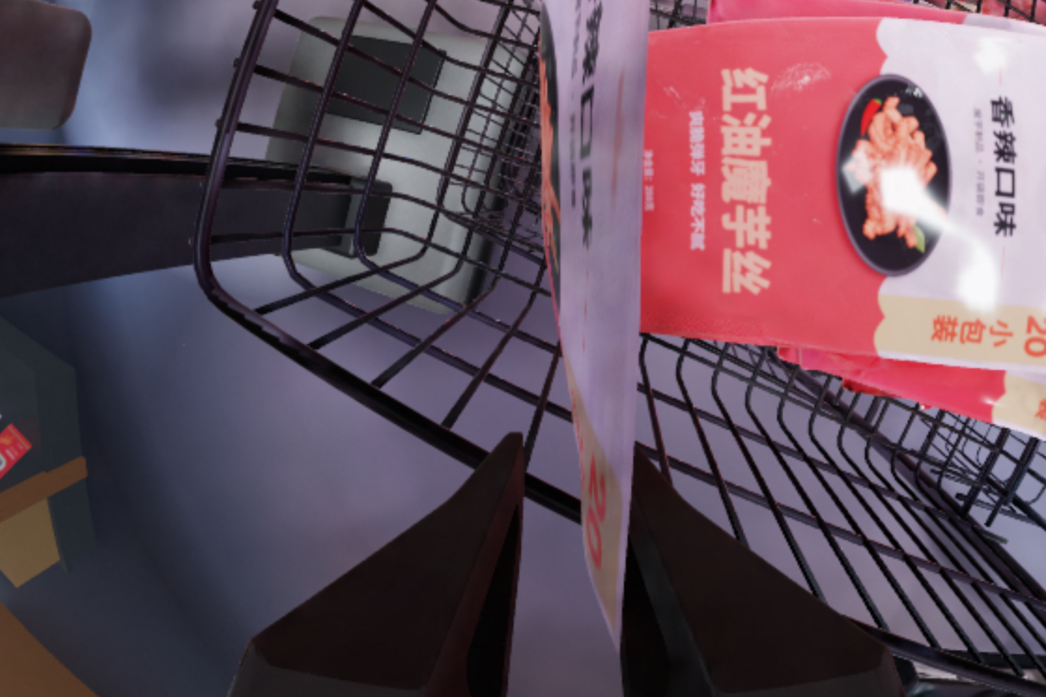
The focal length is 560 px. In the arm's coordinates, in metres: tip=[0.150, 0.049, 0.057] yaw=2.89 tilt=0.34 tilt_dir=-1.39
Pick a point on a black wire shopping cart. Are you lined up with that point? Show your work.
Black wire shopping cart: at (256, 322)
Where the gripper would land: (579, 425)
Gap right in the image ~ -0.116 m
Gap up in the image ~ 0.016 m
Image right, in the arm's axes = (cos(yaw), sin(yaw)) = (cos(2.89), sin(2.89)) = (-0.969, 0.249)
Image up, in the arm's axes = (-sin(yaw), cos(yaw)) = (-0.249, -0.969)
Move = gap right * image right + gap up * image up = -0.116 * (-0.969, 0.249) + 0.016 * (-0.249, -0.969) = (0.108, -0.044) m
New position = tip + move = (0.150, 0.049) + (0.108, -0.044) = (0.258, 0.005) m
Length of the move = sqrt(0.108**2 + (-0.044)**2) = 0.117 m
Lined up (within 0.02 m)? 0.117 >= 0.02, so no
